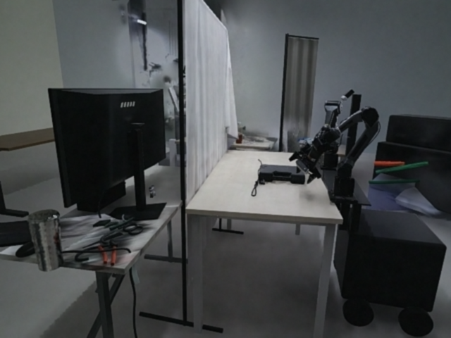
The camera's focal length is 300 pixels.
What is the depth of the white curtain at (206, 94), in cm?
169.2
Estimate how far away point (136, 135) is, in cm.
123.0
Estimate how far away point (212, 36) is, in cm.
181.1
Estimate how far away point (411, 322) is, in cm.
159.7
